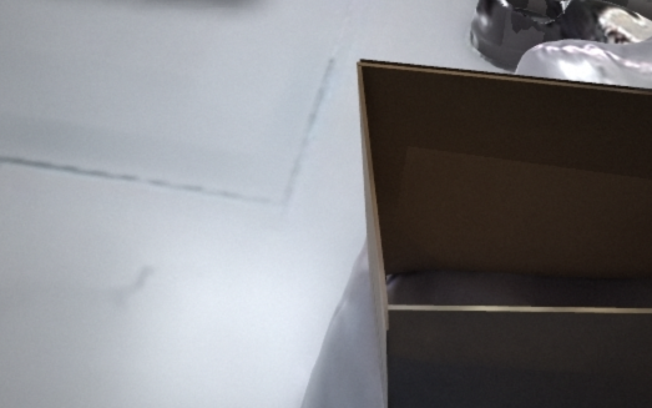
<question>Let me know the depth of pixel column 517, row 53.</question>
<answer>1097 mm.</answer>
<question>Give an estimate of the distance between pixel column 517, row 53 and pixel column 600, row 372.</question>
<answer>624 mm.</answer>
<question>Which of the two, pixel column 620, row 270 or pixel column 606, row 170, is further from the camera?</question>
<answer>Pixel column 620, row 270.</answer>
